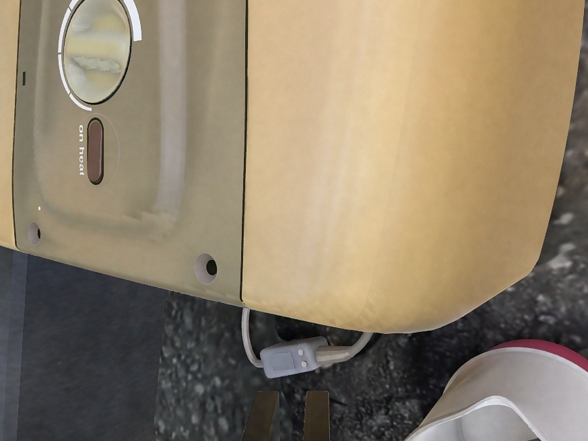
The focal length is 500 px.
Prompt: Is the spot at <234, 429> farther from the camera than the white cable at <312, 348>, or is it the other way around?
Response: Farther: the spot at <234, 429>

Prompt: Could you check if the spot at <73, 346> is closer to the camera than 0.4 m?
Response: no

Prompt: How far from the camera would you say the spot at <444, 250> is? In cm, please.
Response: I'd estimate 20.7 cm.

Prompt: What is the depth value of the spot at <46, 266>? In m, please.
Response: It's 0.589 m away.

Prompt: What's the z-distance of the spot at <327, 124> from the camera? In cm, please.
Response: 19.3 cm or so.

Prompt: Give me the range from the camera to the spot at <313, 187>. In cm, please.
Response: Somewhere near 19.6 cm.

